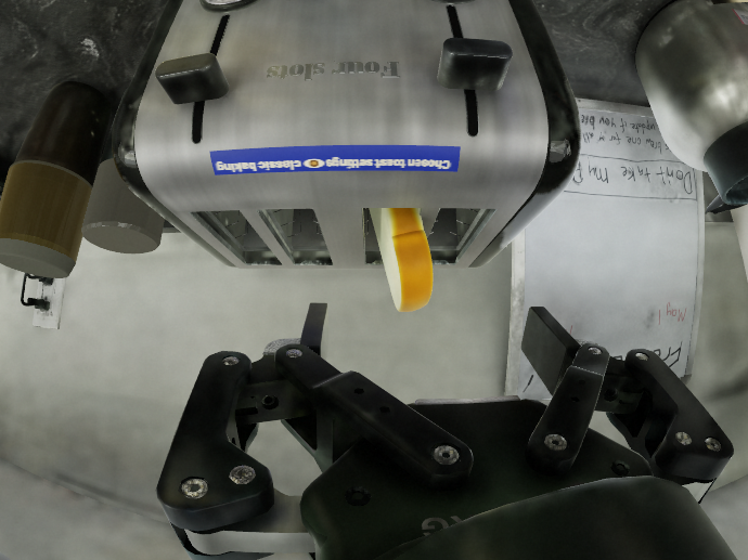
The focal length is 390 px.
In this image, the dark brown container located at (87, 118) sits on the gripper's left.
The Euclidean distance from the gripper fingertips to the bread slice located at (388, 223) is 8.6 centimeters.
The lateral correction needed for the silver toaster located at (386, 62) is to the left.
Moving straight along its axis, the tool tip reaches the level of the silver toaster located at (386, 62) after 5.4 centimeters.
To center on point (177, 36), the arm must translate left.
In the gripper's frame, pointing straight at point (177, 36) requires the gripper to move up.
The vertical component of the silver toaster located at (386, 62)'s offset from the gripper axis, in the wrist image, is 11.6 centimeters up.
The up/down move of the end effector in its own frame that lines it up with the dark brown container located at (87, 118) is 11.4 centimeters up.
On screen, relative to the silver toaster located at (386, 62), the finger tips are lower.
